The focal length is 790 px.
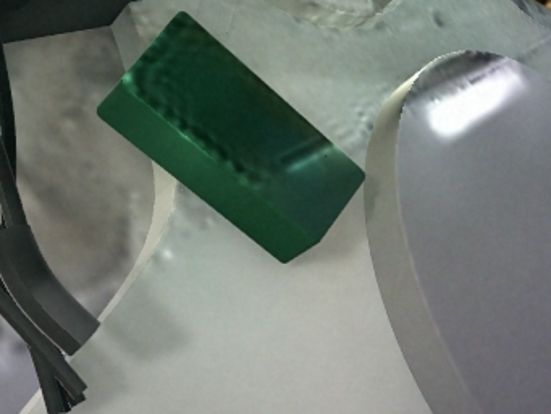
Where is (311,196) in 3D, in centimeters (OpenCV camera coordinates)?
(1.7, -0.5, 37.8)

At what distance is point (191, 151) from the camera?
0.35m

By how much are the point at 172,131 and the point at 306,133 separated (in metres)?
0.08

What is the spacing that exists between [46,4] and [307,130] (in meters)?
0.14

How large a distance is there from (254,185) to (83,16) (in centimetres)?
12.3

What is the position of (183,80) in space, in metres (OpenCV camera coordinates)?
(-0.042, -0.058, 0.360)

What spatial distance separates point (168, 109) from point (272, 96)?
0.07 metres

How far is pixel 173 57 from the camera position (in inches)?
14.29

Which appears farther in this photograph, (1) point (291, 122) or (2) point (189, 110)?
(1) point (291, 122)

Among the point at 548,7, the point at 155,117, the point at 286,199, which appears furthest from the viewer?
the point at 548,7

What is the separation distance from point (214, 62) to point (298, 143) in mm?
57

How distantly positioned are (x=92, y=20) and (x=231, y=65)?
7.6 cm

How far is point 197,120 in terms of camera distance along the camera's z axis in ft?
1.16

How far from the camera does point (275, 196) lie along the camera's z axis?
36.3 cm

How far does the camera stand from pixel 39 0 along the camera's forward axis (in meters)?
0.35

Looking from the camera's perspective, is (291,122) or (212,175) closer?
(212,175)

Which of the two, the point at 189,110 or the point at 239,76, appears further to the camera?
the point at 239,76

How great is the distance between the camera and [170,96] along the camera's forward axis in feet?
1.15

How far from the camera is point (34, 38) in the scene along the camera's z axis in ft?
1.25

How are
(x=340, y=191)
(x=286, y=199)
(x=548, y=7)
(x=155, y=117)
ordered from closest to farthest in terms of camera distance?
(x=155, y=117), (x=286, y=199), (x=340, y=191), (x=548, y=7)

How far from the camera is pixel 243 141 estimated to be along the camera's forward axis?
36.6 centimetres

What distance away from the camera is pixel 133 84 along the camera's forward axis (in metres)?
0.34

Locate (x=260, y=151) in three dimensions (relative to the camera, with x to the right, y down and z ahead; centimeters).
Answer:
(-0.7, -2.6, 37.1)
